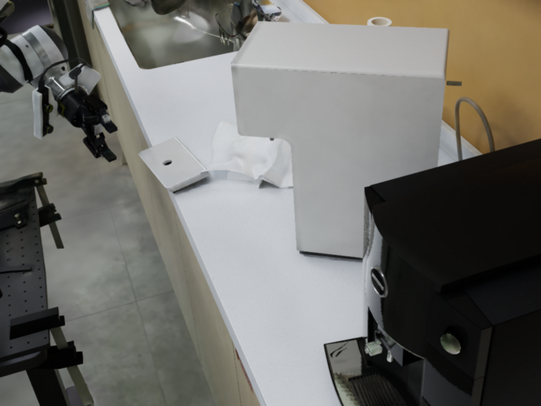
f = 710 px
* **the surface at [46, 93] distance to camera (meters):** 1.52
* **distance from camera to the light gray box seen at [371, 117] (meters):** 1.09
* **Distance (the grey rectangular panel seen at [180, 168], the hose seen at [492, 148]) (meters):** 0.65
